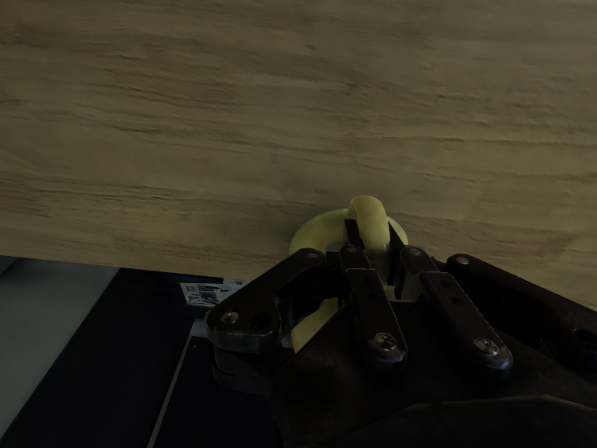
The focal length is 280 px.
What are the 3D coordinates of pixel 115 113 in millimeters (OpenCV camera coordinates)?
(-135, -81, 204)

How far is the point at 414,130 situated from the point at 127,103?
207 mm

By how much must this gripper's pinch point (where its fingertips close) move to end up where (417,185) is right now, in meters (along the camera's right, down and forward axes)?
(0.057, -0.039, 0.058)

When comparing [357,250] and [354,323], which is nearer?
[354,323]

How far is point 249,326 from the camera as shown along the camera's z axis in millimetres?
82

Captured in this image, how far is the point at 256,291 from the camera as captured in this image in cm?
9.8

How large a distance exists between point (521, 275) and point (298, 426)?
335mm

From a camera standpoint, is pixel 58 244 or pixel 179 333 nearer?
pixel 58 244

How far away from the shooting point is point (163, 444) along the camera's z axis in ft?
1.908

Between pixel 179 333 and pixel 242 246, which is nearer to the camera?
pixel 242 246

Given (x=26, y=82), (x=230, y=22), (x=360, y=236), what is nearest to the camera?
(x=360, y=236)

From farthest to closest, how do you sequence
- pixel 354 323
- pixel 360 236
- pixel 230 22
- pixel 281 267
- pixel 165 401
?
pixel 165 401 > pixel 230 22 > pixel 360 236 > pixel 281 267 > pixel 354 323

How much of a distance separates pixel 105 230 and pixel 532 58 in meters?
0.375

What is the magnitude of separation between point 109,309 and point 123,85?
0.887m

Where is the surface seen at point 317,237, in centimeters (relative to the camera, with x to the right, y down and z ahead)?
(1.3, 1.0, 19.6)

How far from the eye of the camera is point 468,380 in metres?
0.069

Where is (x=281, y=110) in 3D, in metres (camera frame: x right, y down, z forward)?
(-0.012, -0.080, 0.196)

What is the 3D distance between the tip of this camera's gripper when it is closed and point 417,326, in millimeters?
89

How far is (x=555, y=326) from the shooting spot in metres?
0.085

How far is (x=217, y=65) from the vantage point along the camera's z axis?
0.589ft

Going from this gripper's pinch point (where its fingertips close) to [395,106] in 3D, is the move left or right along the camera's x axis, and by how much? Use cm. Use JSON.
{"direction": "right", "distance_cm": 2.5}

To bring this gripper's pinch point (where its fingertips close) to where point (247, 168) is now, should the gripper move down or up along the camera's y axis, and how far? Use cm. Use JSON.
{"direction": "up", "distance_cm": 5.3}

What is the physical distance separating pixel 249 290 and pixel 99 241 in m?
0.278

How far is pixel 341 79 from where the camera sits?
18.1 cm

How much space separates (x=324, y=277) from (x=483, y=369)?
6.4 centimetres

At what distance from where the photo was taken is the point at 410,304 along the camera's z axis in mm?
96

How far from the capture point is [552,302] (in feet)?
0.307
